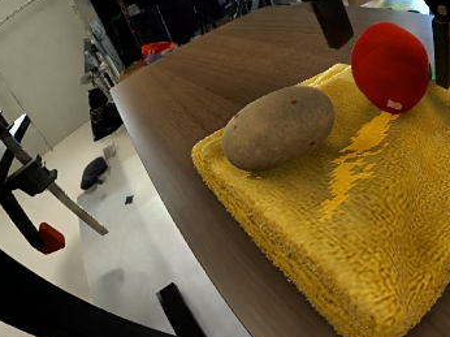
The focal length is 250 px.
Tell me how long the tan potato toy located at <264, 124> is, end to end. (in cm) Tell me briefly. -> Maybe 5.9 cm.
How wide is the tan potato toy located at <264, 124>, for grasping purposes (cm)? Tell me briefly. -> Best guess: 3.5 cm.
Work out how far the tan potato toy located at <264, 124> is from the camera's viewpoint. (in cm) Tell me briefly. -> 11.2 cm.
